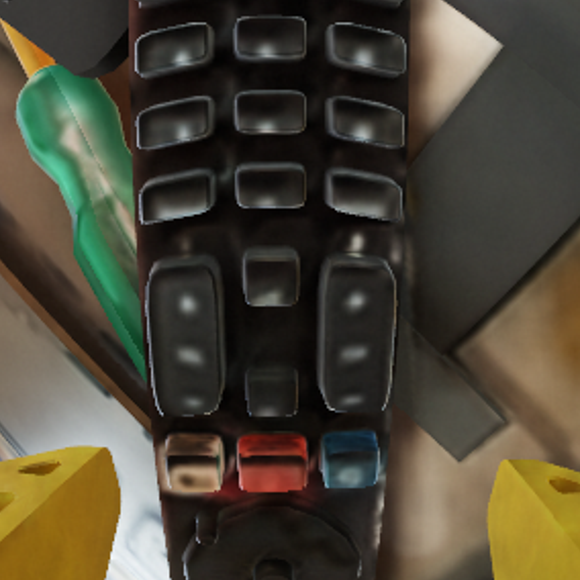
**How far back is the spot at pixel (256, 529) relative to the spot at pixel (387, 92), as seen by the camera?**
around 2.0 cm

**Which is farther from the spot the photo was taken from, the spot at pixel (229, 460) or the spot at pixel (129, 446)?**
the spot at pixel (129, 446)

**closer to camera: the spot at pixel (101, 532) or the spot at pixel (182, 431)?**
the spot at pixel (101, 532)

